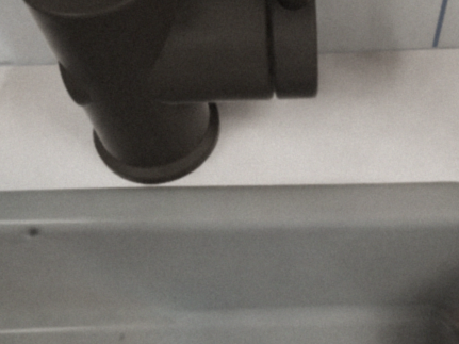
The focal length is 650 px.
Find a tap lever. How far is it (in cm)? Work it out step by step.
Location: (290, 53)
Opposite edges: (270, 35), (317, 34)
Span in pixels = sqrt((317 - 270)**2 + (35 - 34)**2) = 47 px
Actual span ~ 1.0 cm
Depth = focal length * actual span / span in pixels = 650 * 1.0 / 47 = 13.8 cm
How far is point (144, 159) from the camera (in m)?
0.176
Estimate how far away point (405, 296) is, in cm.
22.0
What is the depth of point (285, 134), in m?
0.191
